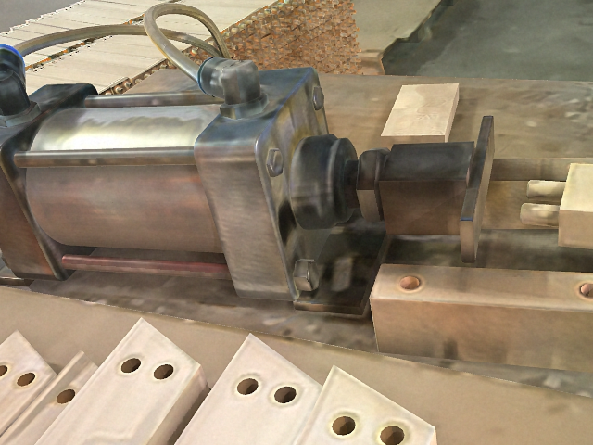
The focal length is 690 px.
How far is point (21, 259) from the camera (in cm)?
40.4
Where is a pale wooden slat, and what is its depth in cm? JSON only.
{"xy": [587, 197], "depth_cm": 31.0}
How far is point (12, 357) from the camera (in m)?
0.33
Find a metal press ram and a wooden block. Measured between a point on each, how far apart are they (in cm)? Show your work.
Metal press ram: pixel (446, 171), depth ≈ 32.8 cm
Wooden block: pixel (417, 303), depth ≈ 30.4 cm
Difference in the image plane ≈ 6.3 cm
Depth difference = 32.8 − 30.4 = 2.4 cm
Total distance = √(difference in the image plane² + depth difference²) = √(6.3² + 2.4²) = 6.7 cm
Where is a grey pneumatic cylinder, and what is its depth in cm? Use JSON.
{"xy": [270, 154], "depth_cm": 32.2}
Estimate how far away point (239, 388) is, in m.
0.26
